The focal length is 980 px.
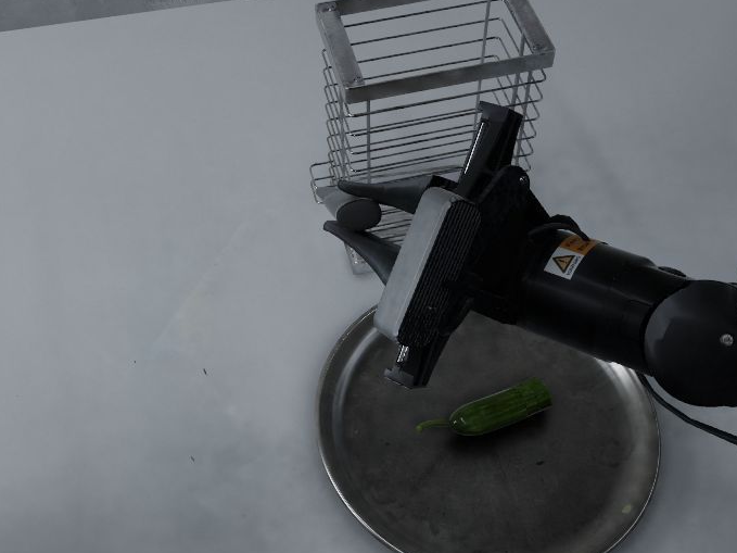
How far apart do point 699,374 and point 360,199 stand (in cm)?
21.0

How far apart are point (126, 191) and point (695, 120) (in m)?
0.56

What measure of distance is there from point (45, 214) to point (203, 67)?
237 mm

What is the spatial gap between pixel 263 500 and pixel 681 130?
56.4 centimetres

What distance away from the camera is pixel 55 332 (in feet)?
2.57

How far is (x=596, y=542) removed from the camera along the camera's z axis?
0.69m

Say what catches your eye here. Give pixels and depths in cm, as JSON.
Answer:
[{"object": "silver wire holder", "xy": [352, 86], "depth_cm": 67.5}, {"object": "green vegetable", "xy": [499, 414], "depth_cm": 73.5}, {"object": "black handled utensil", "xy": [355, 210], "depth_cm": 56.0}]

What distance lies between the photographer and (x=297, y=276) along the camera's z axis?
83.5 cm

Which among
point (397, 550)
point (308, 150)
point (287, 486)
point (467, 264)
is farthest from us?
point (308, 150)

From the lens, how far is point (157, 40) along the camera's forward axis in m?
1.02

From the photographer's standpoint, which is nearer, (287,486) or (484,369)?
(287,486)

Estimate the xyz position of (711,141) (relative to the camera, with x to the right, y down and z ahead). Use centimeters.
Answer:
(33.8, -13.2, 97.2)

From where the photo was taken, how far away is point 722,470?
74.5cm

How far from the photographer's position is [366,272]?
0.84 m

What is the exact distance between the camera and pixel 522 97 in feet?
3.27

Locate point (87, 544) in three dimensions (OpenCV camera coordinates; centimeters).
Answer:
(-19.6, 18.7, 67.7)

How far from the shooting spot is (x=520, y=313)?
1.670 feet

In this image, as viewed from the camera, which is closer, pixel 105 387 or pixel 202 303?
pixel 105 387
